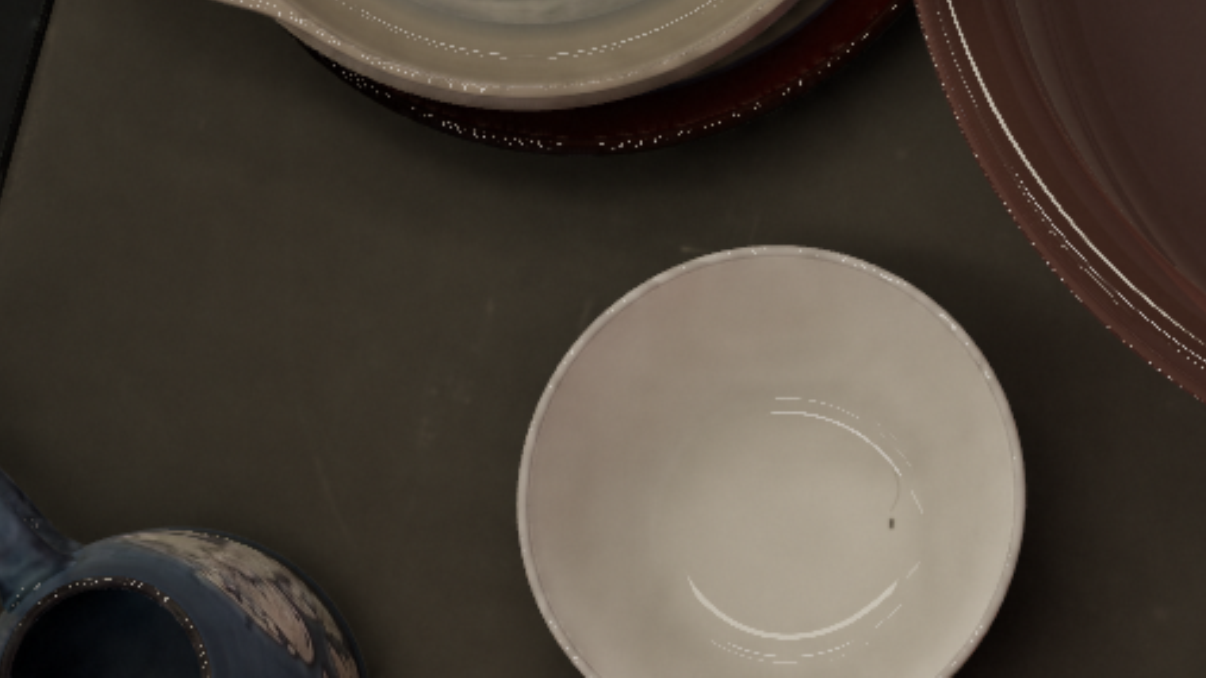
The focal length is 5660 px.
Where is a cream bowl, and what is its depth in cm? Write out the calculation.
Position in the image: (695, 436)
Edge pixels: (521, 461), (1022, 461)
Apparent span = 1022 - 521 = 501 px
Actual span ≈ 11.7 cm
Depth = focal length * actual span / apparent span = 5660 * 11.7 / 501 = 132.2 cm
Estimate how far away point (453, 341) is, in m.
1.392
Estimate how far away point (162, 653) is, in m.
1.371
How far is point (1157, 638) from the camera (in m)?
1.363
